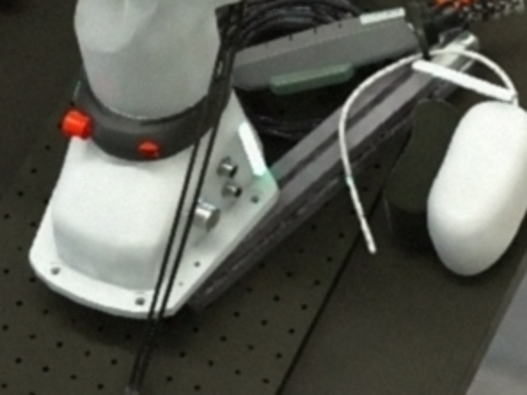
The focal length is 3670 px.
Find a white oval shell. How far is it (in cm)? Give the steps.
Position in the image: (469, 204)
Edge pixels: (443, 261), (484, 81)
Size in pixels = √((484 − 443)² + (261 − 81)²) = 185 px
True size ≈ 15.8 cm
Depth = focal length × true size ÷ size in pixels = 3670 × 15.8 ÷ 185 = 313.4 cm
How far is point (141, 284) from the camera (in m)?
3.002
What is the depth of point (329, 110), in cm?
318.9
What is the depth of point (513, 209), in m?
3.057
